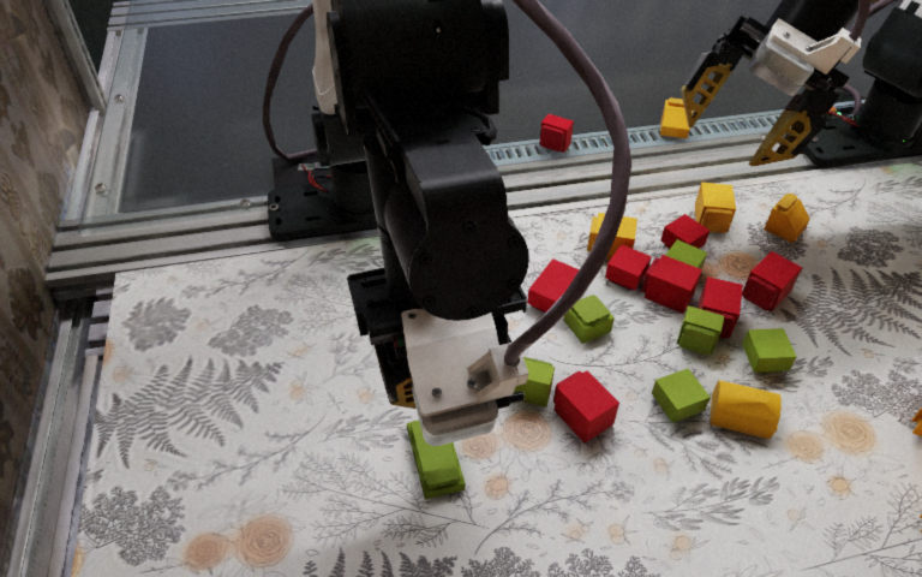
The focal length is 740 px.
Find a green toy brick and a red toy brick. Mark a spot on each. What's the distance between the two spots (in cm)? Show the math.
Green toy brick: at (773, 360), depth ~ 62.2 cm
Red toy brick: at (574, 409), depth ~ 57.9 cm
Gap across the image ~ 17.7 cm
Depth gap = 62.2 - 57.9 = 4.3 cm
Total distance = sqrt(gap across the image**2 + depth gap**2) = sqrt(17.7**2 + 4.3**2) = 18.2 cm
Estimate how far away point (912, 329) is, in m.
0.673
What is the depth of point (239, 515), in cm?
54.8
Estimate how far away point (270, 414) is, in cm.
60.9
